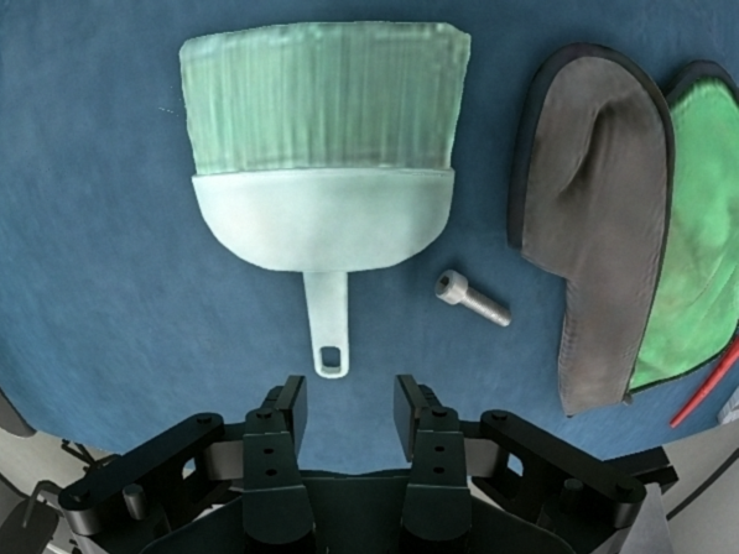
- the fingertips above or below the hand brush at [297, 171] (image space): below
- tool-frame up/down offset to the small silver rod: 0.043 m up
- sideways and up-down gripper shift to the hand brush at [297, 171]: 0.023 m left and 0.096 m up
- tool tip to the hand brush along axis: 0.013 m
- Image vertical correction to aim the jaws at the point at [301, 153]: up
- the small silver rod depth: 0.172 m
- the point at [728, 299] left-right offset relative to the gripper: 0.293 m right
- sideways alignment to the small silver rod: 0.053 m right
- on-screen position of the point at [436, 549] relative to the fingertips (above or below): below
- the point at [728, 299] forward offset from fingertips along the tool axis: 0.025 m
